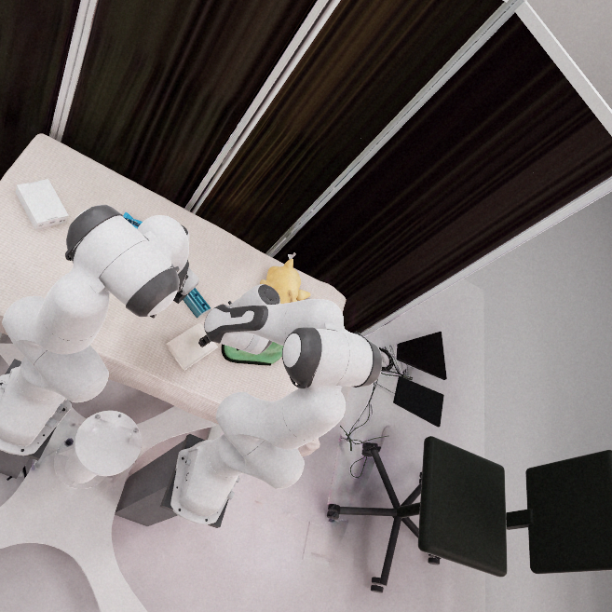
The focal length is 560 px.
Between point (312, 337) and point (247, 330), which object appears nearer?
point (312, 337)

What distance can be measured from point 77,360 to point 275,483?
518 mm

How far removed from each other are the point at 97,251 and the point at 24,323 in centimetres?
28.9

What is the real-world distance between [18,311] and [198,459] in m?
0.613

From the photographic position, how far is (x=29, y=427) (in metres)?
1.339

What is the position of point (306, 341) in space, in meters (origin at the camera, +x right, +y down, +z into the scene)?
(0.002, 0.068, 1.076)

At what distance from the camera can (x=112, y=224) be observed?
37.75 inches

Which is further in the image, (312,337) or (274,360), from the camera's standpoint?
(274,360)

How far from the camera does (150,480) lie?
1.826 meters

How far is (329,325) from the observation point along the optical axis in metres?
1.173

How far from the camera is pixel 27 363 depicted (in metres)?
1.248

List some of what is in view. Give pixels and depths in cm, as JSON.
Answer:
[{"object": "white box", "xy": [48, 207], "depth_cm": 164.6}]

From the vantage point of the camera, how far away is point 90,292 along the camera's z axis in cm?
96.0

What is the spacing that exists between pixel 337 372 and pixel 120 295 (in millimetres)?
431

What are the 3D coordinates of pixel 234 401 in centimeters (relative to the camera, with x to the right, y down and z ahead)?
(-16.6, 22.1, 130.2)

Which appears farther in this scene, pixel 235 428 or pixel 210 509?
pixel 210 509

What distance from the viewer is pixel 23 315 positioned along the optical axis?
44.26 inches

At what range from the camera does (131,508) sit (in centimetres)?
194.7
